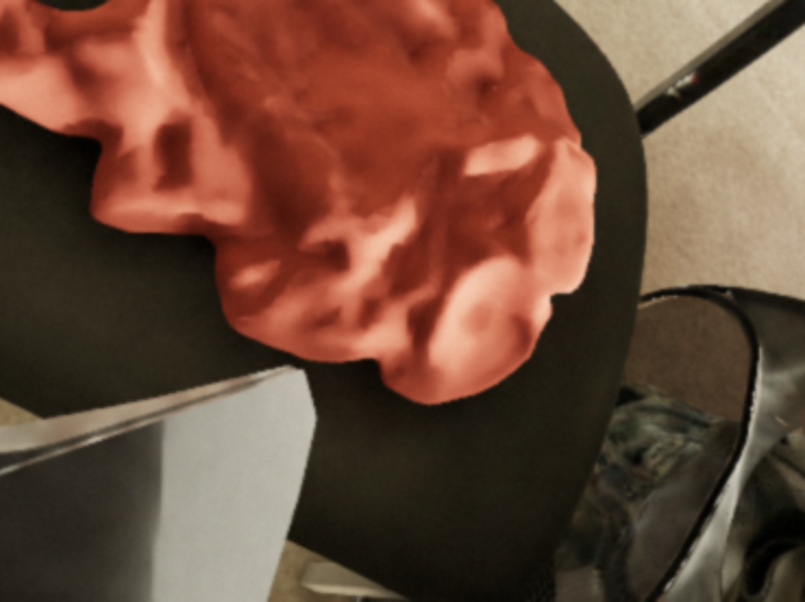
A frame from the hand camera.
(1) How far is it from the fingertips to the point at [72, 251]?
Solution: 41.7 centimeters
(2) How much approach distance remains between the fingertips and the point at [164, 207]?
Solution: 26.2 centimeters
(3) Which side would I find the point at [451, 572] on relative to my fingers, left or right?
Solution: Left
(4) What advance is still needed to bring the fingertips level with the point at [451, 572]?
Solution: 17.9 centimeters
